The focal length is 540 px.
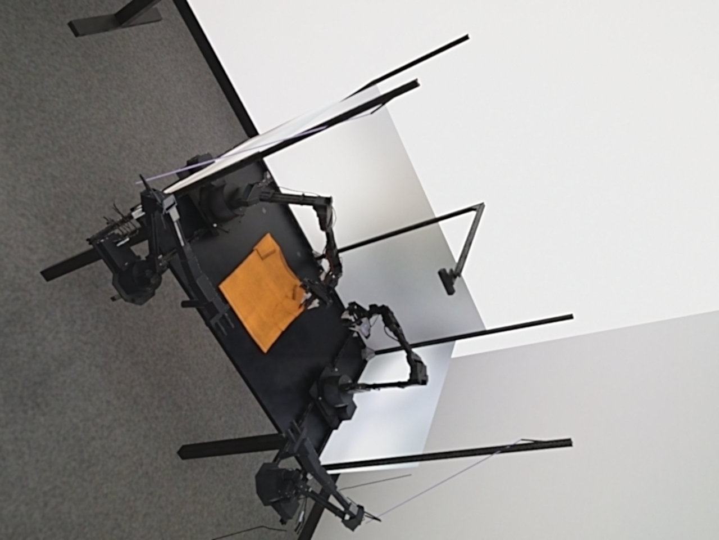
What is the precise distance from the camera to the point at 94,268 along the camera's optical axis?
2396 millimetres

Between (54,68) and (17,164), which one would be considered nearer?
(17,164)

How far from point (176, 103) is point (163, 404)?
1.69m

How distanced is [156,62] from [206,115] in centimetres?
40.0

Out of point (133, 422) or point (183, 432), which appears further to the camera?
point (183, 432)

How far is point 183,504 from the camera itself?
2485 mm

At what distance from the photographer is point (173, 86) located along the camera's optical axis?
3109 mm

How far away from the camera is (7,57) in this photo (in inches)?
90.34

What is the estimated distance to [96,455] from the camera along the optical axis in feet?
7.22

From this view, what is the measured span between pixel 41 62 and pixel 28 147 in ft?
1.46

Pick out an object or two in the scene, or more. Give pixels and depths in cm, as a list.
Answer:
- shirt (263, 293): 217.1 cm

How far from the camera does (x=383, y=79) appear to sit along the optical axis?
2006mm

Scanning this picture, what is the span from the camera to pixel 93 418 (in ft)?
7.30

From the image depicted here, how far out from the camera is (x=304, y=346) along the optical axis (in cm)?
232.0

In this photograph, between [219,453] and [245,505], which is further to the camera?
[245,505]

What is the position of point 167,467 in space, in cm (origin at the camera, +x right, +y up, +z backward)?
(-87.7, -90.0, -246.4)

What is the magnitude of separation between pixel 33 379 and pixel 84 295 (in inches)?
16.10

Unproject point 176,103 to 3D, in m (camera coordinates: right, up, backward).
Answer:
(-1.052, 0.955, -3.090)
